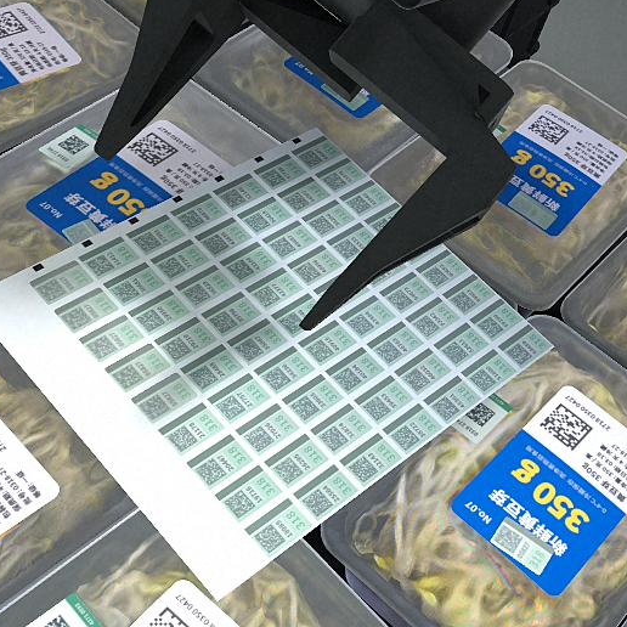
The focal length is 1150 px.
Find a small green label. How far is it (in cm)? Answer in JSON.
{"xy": [174, 393], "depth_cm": 50.5}
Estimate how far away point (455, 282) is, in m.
0.583
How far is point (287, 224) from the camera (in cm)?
58.4
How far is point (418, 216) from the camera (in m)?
0.367
